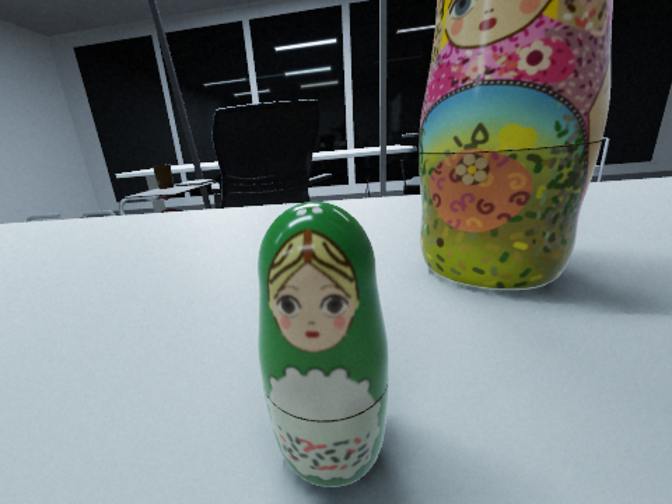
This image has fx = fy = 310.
* **estimated depth of the green doll at column 342, row 364:** 0.06m.
* **which nearer the large pink doll at column 492, row 234 vs the office chair at column 279, row 154:** The large pink doll.
* **range the green doll at column 342, row 364 to the office chair at column 279, row 154:** 1.35m.
* **the surface at column 63, row 492 camera distance:** 0.07m.
* **camera-to-surface at column 67, row 371 distance:** 0.12m.
* **range the large pink doll at column 492, row 234 to the surface at column 392, row 359:** 0.08m.
